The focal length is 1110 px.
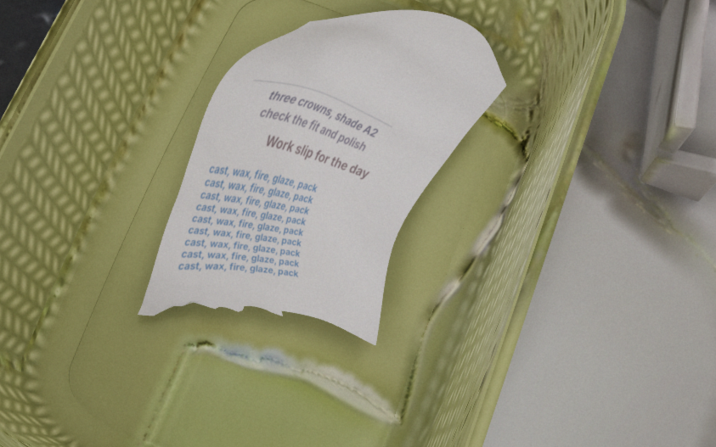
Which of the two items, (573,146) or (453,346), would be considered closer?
(573,146)

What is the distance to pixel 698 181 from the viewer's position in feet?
1.049

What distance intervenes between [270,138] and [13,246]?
0.232ft

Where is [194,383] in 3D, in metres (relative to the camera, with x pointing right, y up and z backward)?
(-0.044, -0.044, -0.306)

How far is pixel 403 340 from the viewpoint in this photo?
1.023 ft

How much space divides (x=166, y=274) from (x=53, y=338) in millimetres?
35

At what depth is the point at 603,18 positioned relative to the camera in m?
0.260

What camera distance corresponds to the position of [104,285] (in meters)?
0.312

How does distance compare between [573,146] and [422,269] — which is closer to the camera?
[573,146]

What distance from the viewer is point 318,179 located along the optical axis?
0.291m

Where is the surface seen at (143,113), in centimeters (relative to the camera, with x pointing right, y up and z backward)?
(-6.1, 3.2, -31.9)

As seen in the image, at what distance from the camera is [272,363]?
0.309 metres

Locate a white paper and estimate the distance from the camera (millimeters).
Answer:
[371, 132], 293 millimeters

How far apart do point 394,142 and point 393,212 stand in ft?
0.061

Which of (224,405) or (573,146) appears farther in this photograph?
(224,405)

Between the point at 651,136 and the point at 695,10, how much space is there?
42 millimetres

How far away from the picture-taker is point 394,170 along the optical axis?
0.292 m

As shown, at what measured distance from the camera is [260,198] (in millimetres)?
295
